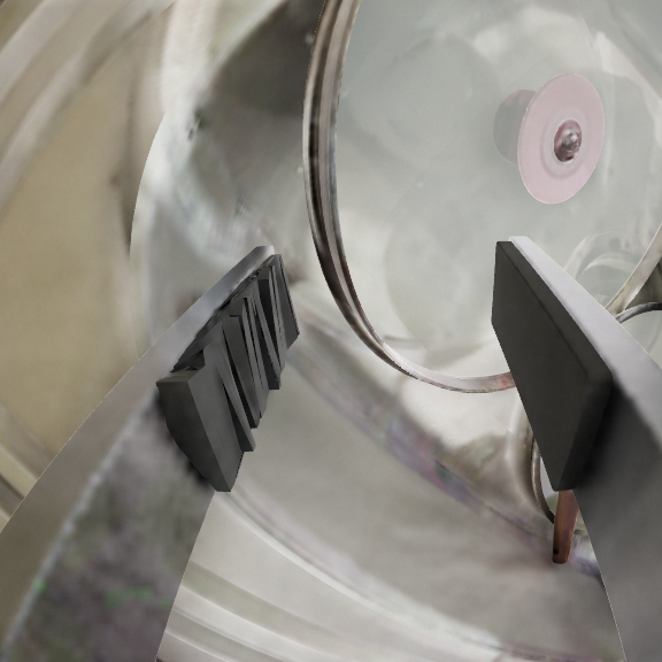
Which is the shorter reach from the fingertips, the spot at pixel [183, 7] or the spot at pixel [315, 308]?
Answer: the spot at pixel [183, 7]
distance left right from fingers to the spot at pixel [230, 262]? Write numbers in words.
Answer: left six centimetres
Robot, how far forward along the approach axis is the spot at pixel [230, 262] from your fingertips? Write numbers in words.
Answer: five centimetres
